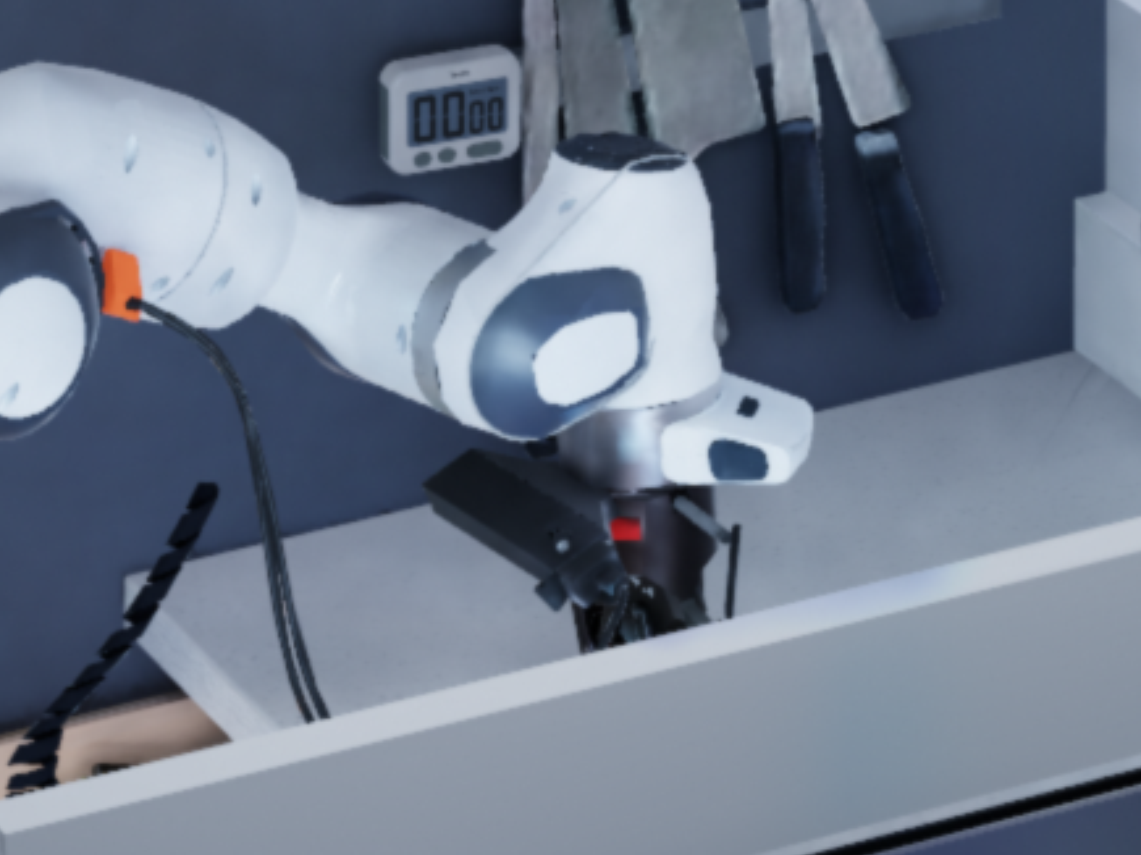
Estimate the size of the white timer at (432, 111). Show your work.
Real size ≈ 8.3 cm
Opposite edges: (380, 120), (518, 97)
Apparent size = √((518 - 380)² + (120 - 97)²) = 140 px
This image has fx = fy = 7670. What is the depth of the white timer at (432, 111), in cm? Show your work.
Distance = focal length · real size / apparent size = 7670 · 8.3 / 140 = 454.7 cm
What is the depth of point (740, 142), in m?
4.49
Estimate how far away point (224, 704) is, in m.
4.31
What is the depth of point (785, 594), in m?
4.37
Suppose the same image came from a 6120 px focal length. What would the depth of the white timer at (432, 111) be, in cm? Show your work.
Distance = focal length · real size / apparent size = 6120 · 8.3 / 140 = 362.8 cm
